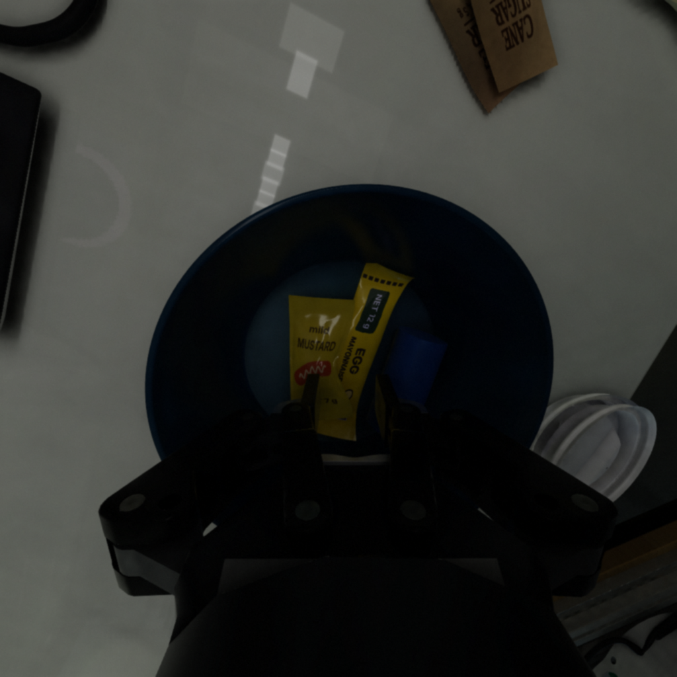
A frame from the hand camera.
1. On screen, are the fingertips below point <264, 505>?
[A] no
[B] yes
A
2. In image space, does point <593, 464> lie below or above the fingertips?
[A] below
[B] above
A
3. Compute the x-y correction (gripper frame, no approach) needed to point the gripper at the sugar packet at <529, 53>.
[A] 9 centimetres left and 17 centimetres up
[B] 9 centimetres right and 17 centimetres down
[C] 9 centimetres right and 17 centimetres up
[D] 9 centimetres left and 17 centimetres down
C
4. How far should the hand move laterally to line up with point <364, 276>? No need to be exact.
1 centimetre right
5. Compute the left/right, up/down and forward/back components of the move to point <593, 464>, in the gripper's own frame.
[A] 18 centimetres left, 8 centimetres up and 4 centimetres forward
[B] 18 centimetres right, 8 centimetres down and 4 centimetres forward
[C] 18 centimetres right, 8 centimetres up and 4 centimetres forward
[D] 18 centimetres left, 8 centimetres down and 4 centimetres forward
B
